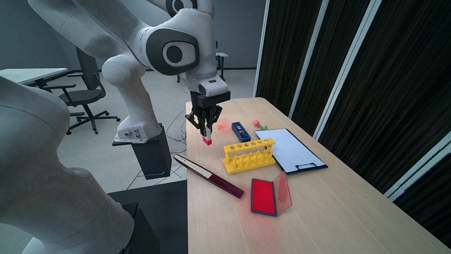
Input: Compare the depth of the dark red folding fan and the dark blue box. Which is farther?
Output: the dark blue box
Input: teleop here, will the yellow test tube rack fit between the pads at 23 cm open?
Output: yes
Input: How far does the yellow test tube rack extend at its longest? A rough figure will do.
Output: approximately 22 cm
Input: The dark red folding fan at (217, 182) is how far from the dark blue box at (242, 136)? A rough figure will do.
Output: approximately 29 cm
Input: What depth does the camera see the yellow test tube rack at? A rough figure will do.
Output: approximately 60 cm
